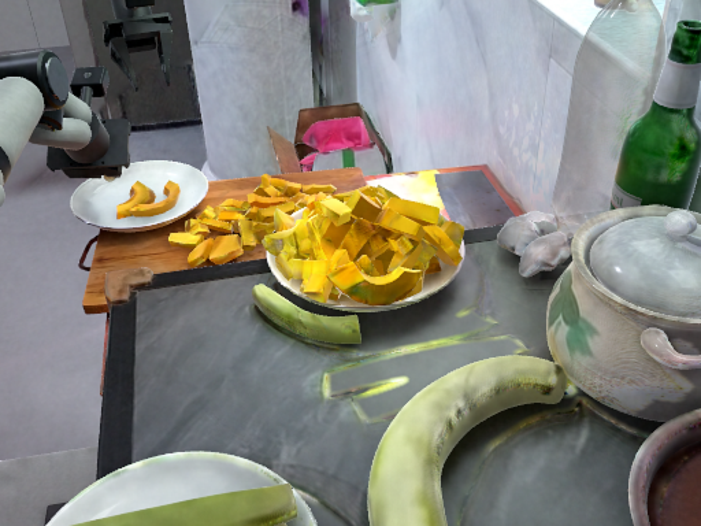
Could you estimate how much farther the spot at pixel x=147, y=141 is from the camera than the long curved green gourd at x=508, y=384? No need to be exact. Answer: 210 cm
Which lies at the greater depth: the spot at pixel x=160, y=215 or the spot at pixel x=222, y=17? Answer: the spot at pixel x=222, y=17
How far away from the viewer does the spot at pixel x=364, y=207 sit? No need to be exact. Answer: 74 cm
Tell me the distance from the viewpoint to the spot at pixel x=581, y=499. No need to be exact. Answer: 57 cm
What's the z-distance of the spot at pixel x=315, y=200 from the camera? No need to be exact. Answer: 80 cm
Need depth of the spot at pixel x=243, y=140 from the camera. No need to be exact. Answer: 227 cm
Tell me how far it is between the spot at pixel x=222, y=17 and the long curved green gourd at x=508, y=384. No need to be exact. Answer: 169 cm
